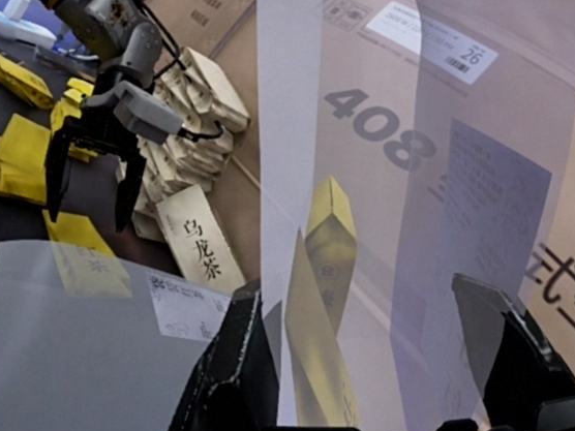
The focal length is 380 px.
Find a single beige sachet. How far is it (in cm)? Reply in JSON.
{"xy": [203, 255], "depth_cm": 38.1}
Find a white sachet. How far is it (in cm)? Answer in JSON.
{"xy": [198, 63], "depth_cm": 39.3}
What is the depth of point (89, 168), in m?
0.417
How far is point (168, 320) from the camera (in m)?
0.240
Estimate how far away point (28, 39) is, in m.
0.500
